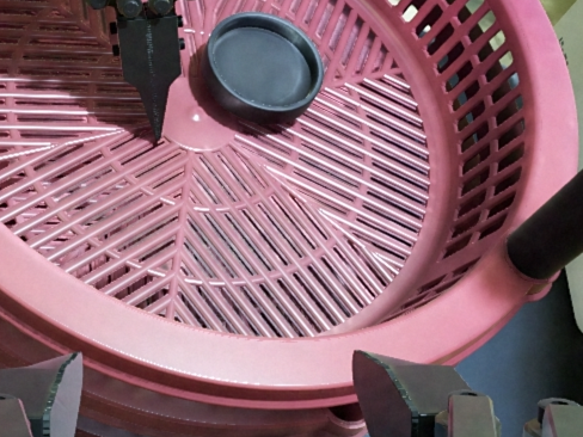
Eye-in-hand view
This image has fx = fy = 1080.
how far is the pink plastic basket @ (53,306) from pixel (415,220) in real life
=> 8.0 inches.
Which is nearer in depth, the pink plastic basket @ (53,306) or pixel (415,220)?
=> The pink plastic basket @ (53,306).
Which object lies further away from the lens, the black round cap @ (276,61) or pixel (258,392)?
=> The black round cap @ (276,61).
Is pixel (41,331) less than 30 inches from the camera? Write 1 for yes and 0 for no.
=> 1
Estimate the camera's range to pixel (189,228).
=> 18.0 inches.
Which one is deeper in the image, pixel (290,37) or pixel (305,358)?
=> Pixel (290,37).
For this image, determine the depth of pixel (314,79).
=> 19.6 inches.
